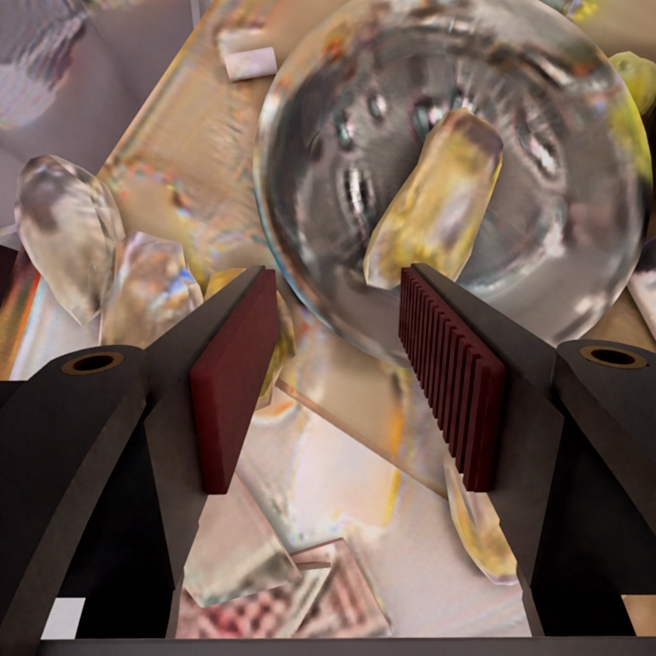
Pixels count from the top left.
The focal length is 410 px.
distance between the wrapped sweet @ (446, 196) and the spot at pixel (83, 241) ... 13cm
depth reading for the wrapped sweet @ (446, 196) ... 15cm
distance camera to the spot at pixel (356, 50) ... 17cm
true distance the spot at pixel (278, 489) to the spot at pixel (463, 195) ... 13cm
